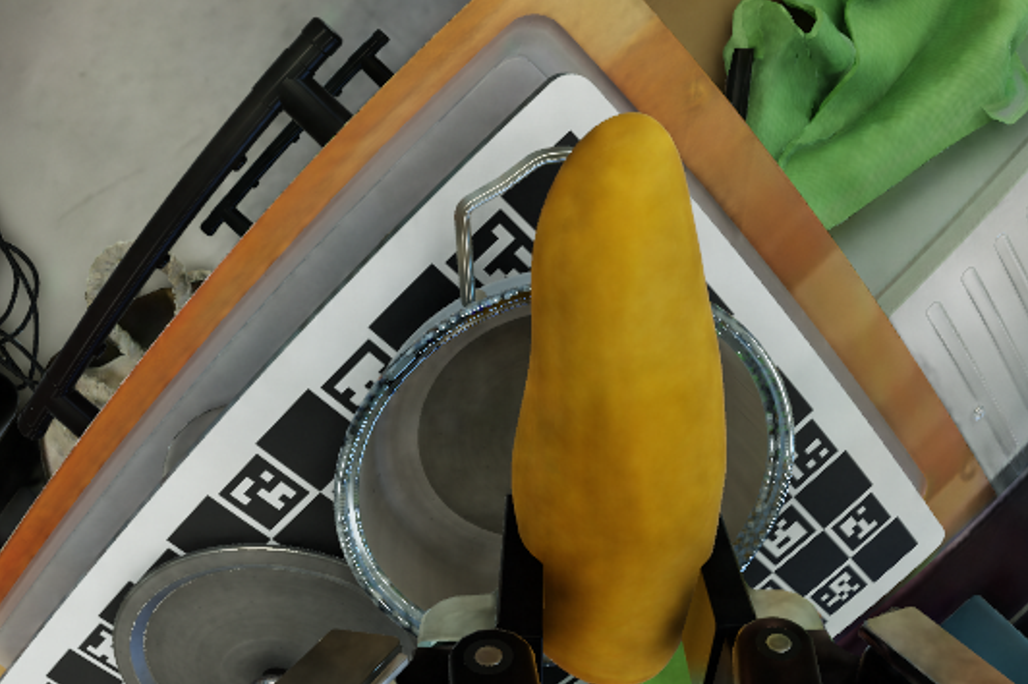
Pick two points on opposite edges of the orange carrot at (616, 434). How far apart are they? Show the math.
Actual span: about 3.2 cm
Opposite edges: (515, 434), (726, 434)
Span in pixels = 726 - 515 = 211 px
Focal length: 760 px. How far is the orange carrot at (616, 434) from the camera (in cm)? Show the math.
Distance = focal length * actual span / span in pixels = 760 * 3.2 / 211 = 11.5 cm
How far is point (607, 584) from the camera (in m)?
0.113
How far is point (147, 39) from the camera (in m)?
0.664
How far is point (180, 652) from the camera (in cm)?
18.7
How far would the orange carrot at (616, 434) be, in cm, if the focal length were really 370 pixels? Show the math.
Distance = focal length * actual span / span in pixels = 370 * 3.2 / 211 = 5.6 cm
